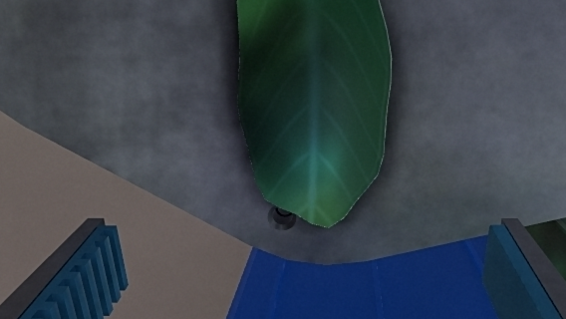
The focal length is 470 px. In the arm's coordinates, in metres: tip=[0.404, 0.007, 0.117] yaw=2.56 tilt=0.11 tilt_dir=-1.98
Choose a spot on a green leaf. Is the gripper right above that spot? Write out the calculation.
Green leaf: at (292, 45)
Going straight down, the gripper lands at: (321, 142)
Error right in the picture ≈ -0.011 m
Error up in the picture ≈ 0.040 m
Picture right, in the arm's axes = (cos(yaw), sin(yaw)) = (cos(2.56), sin(2.56)) = (-0.836, 0.549)
Picture up, in the arm's axes = (-sin(yaw), cos(yaw)) = (-0.549, -0.836)
Move = error right × picture right + error up × picture up = -0.011 × (-0.836, 0.549) + 0.040 × (-0.549, -0.836) = (-0.013, -0.039) m
Goal = tip + move = (0.404, 0.007) + (-0.013, -0.039) = (0.391, -0.032) m
Length of the move = √((-0.013)² + (-0.039)²) = 0.041 m
Lined up (within 0.02 m)? 0.041 ≥ 0.02, so no
